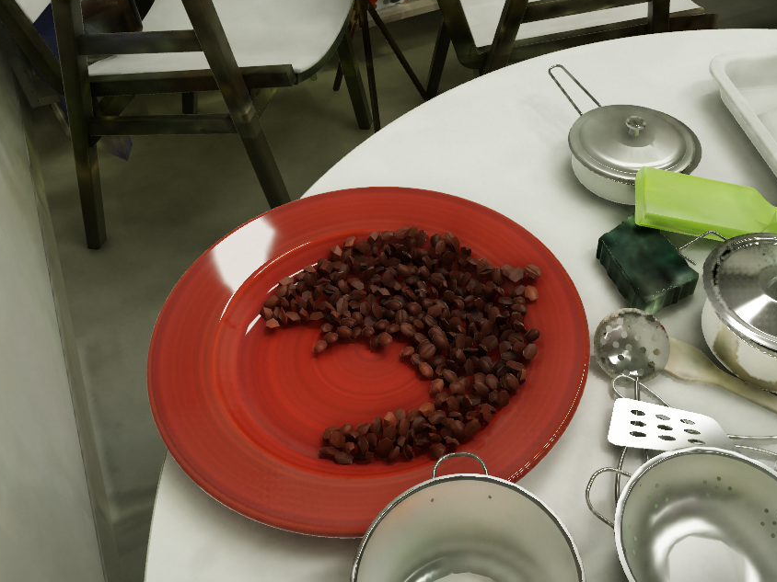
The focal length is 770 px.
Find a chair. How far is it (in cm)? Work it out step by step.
Position in the image: (256, 13)
Edges: (33, 63), (351, 41)
Span in pixels = √((351 - 33)² + (63 - 41)²) = 319 px
Physical span ≈ 64.3 cm
Depth = focal length · physical span / span in pixels = 770 · 64.3 / 319 = 155.2 cm
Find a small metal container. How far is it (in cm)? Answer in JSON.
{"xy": [733, 519], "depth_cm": 39.0}
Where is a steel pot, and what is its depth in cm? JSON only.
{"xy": [759, 374], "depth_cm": 44.9}
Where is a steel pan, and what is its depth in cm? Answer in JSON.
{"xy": [605, 190], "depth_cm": 57.4}
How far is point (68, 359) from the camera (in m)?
1.261
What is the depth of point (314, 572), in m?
0.382
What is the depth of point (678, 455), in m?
0.384
